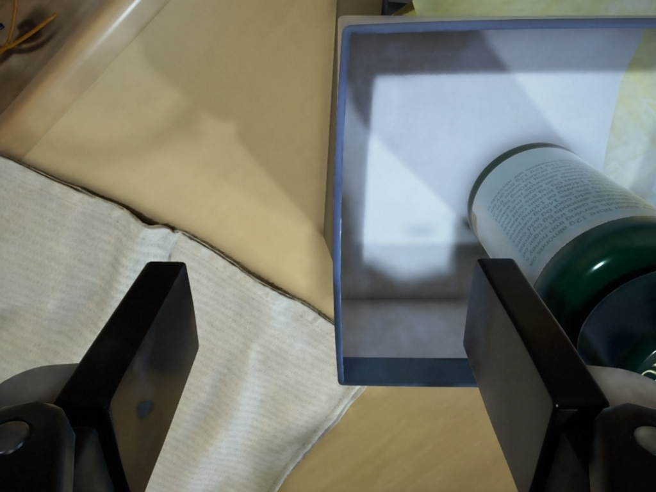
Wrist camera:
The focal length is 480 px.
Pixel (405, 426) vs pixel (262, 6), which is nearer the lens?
pixel (262, 6)
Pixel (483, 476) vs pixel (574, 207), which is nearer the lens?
pixel (574, 207)
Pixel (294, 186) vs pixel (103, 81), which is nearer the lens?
pixel (103, 81)
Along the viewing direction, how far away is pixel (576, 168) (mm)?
162
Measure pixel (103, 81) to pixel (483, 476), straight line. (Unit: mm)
454
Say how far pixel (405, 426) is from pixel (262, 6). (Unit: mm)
341
